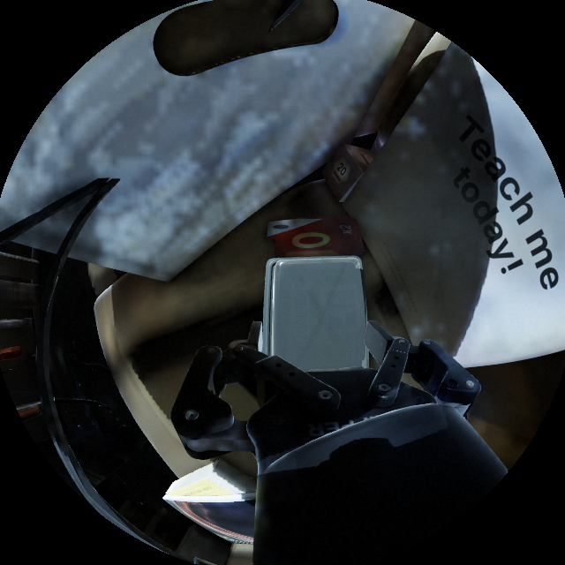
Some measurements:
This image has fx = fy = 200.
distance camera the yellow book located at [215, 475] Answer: 0.138 m
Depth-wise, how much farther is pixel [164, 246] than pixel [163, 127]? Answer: 0.090 m
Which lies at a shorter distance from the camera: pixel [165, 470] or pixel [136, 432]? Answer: Pixel [136, 432]
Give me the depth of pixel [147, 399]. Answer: 0.189 m
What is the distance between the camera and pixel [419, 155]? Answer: 0.121 m
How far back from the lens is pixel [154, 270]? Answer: 0.171 m
